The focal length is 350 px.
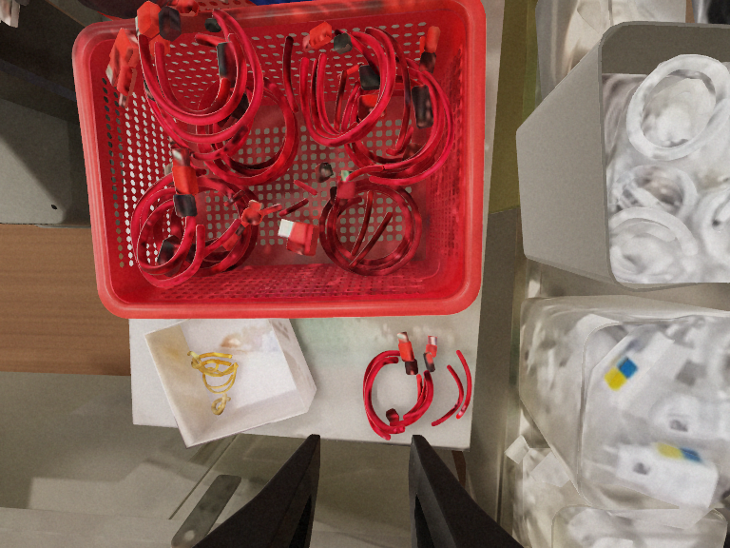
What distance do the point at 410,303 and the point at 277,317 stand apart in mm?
74

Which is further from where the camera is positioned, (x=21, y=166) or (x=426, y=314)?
(x=21, y=166)

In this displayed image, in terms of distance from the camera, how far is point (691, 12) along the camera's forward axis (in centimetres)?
26.7

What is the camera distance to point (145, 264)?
0.204 meters

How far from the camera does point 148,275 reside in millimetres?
212

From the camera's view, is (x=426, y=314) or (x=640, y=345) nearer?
(x=426, y=314)

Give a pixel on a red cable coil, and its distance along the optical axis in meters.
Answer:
[128,47], 0.176 meters

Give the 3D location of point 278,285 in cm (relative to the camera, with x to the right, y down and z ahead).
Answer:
(-5.4, 0.7, 22.2)

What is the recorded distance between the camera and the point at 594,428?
25.7 centimetres

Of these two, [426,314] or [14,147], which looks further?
[14,147]

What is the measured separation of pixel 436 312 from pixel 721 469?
0.233 metres

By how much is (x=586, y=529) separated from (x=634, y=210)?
0.918 feet

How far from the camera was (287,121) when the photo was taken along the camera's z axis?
210mm

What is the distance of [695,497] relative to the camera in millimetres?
236

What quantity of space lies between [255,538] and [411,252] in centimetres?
18.2

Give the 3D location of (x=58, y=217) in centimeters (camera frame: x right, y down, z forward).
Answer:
(-59.1, -10.9, 68.2)

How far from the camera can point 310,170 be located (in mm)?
254

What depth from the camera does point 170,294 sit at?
0.704 feet
